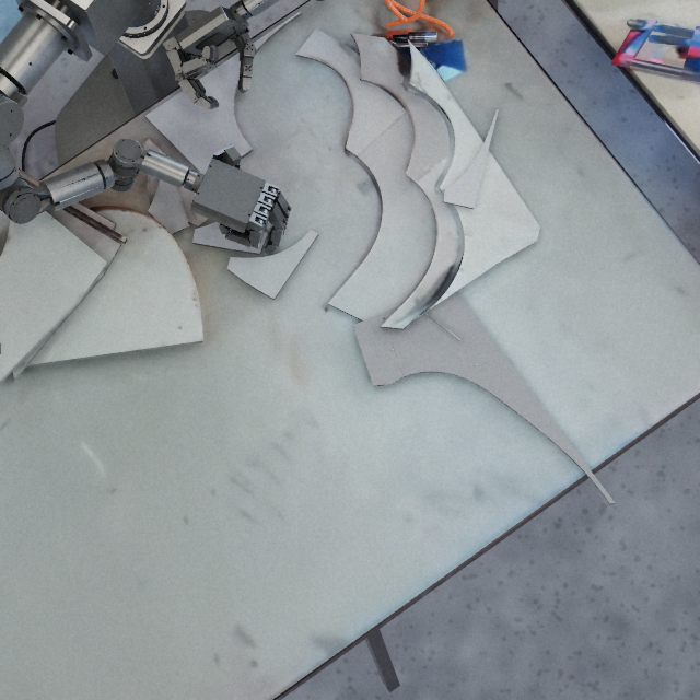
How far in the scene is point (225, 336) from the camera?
4.56m

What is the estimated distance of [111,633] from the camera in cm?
440.6

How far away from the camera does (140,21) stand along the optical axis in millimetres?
4522

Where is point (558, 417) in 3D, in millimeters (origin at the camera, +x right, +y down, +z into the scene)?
(421, 136, 4465)

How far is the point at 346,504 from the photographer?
4.45 meters

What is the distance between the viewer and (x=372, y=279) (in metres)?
4.57

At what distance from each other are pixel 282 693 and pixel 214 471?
473 mm

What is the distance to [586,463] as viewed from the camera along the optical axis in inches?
174.57

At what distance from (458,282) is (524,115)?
406 mm

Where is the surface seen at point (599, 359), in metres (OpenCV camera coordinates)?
(0.509, 0.019, 4.493)

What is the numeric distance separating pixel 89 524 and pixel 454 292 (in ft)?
2.90

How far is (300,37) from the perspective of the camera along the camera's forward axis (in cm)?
474.0

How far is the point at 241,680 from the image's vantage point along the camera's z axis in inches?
171.70

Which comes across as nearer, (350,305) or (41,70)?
(41,70)

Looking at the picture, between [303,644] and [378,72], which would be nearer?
[303,644]

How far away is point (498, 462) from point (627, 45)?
0.90 metres

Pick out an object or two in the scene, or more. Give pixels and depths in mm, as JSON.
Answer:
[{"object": "flat whitish panel", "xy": [508, 229], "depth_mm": 4569}, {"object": "wavy pale grey cutout", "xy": [394, 272], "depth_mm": 4566}, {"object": "curved mauve-grey offcut", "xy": [469, 363], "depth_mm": 4495}, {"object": "scalloped silver-grey strip", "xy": [419, 106], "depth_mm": 4654}]
